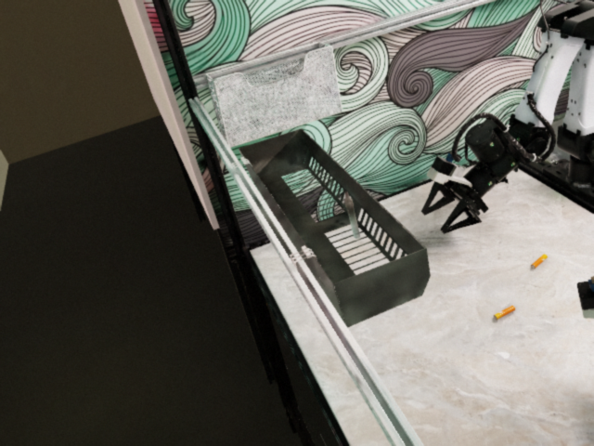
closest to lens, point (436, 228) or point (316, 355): Point (316, 355)
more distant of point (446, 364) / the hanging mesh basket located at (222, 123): The hanging mesh basket located at (222, 123)
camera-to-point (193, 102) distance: 45.0 inches
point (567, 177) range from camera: 50.7 inches
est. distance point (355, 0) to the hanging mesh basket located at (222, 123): 16.0 inches
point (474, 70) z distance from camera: 56.1 inches
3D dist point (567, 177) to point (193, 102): 33.8 inches
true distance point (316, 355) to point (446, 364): 9.2 inches
